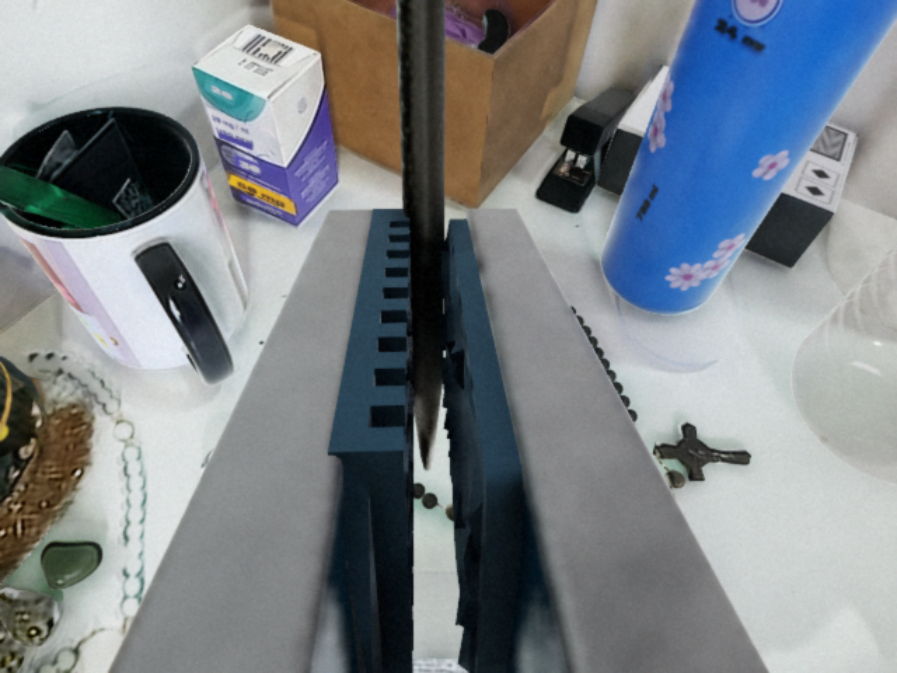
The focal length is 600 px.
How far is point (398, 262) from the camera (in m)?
0.05
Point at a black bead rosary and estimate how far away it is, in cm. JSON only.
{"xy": [695, 452], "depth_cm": 30.2}
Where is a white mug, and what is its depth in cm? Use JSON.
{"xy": [184, 258], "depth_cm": 26.6}
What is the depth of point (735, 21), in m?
0.22
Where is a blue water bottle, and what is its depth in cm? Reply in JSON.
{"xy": [764, 68], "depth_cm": 22.6}
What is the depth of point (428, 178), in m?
0.06
